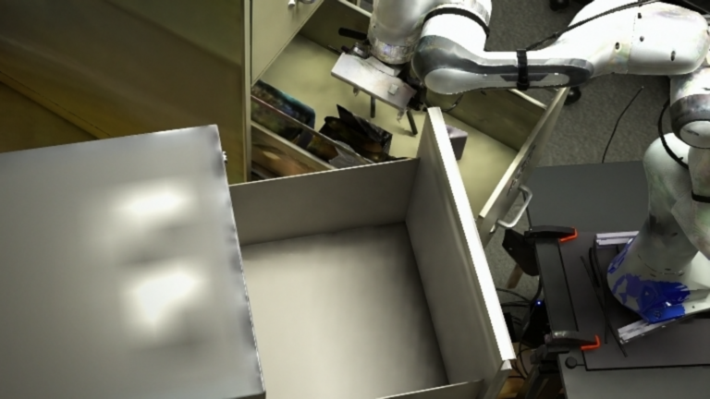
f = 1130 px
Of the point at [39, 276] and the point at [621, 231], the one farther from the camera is the point at [621, 231].
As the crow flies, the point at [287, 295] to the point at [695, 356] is 0.9 metres.
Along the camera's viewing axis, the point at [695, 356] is 2.2 metres out.
